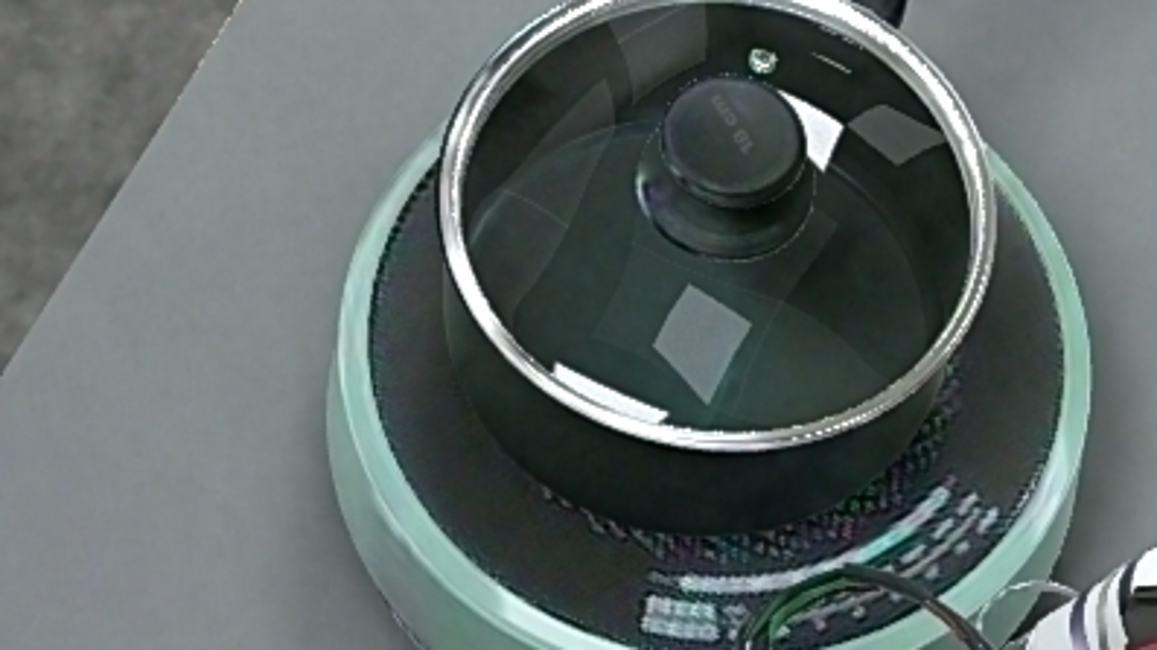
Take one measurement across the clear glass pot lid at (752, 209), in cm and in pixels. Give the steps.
True size: about 19.2 cm
Opposite edges: (440, 209), (995, 209)
Size in the image = 995 - 440 = 555 px
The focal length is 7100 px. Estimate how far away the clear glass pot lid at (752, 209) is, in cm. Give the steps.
Depth = focal length * true size / size in the image = 7100 * 19.2 / 555 = 245.6 cm
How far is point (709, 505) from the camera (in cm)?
245.0
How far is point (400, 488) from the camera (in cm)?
248.2
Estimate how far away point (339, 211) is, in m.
2.619
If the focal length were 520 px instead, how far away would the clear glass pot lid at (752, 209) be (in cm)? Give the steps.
Depth = focal length * true size / size in the image = 520 * 19.2 / 555 = 18.0 cm
